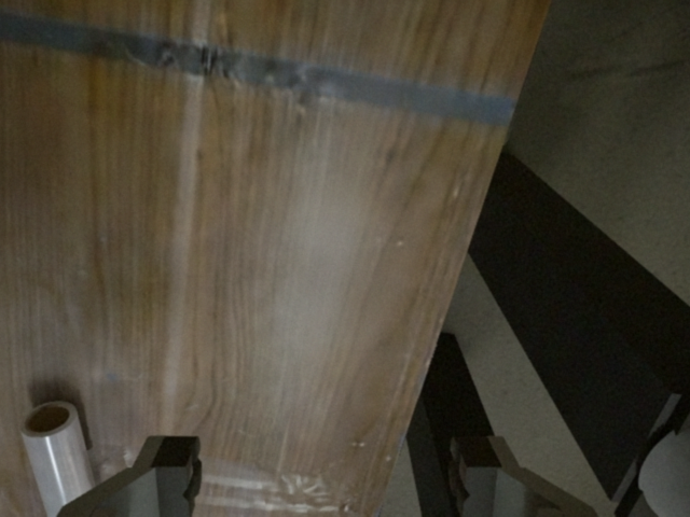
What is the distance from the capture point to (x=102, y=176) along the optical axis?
0.40 metres

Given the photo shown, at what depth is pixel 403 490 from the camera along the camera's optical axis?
1.78m

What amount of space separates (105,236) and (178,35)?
0.16 m

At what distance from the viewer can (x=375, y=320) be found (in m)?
0.47

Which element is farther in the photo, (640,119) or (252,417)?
(640,119)

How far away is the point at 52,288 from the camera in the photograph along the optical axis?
43.7 cm

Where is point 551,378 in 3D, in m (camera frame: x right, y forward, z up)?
(0.262, 0.723, -0.153)

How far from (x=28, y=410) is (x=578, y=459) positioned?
1679 millimetres

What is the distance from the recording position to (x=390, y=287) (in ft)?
1.48

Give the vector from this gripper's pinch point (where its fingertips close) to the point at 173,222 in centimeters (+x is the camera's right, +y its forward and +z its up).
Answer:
(-12.5, 24.8, 8.7)

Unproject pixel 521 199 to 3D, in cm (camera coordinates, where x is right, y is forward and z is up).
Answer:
(30.6, 98.8, 10.2)

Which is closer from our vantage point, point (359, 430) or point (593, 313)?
point (359, 430)

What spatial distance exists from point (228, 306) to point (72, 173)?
0.505 feet

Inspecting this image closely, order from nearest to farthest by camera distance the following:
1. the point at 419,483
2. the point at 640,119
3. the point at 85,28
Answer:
the point at 85,28
the point at 419,483
the point at 640,119

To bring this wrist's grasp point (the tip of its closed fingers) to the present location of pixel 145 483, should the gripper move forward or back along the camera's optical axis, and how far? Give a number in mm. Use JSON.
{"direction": "back", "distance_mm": 26}

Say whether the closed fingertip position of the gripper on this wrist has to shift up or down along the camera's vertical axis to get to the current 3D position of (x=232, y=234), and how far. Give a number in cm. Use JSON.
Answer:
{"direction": "up", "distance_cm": 7.8}

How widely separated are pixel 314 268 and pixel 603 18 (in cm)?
106.6

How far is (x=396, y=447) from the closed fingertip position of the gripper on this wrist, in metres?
0.38

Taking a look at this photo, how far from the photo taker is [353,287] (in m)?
0.45

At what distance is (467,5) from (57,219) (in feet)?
1.07

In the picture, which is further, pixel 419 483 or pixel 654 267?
pixel 654 267

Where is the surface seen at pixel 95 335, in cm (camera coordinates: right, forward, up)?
(-20.9, 45.9, -6.5)

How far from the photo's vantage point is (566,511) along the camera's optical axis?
133 mm

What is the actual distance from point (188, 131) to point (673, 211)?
1.35 metres

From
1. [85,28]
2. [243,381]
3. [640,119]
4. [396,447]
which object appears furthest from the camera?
[640,119]

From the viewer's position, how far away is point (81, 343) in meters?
0.46

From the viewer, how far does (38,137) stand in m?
0.38
